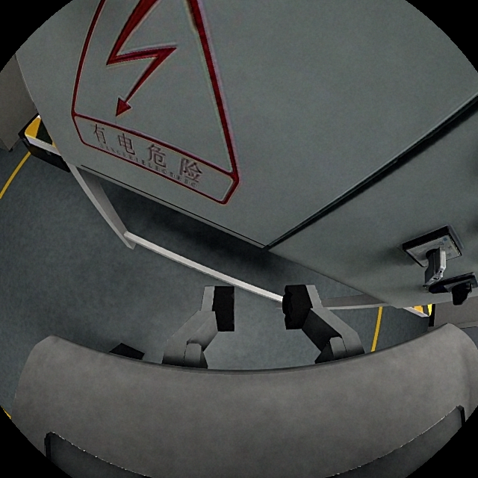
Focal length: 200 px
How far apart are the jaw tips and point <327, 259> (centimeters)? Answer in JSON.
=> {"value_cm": 14.5}
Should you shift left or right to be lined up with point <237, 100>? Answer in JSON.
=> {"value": "left"}
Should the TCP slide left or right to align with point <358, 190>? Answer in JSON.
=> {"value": "right"}
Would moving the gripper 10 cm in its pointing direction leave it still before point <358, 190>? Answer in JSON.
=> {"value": false}
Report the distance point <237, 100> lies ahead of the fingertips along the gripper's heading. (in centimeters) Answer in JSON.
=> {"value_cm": 3.9}
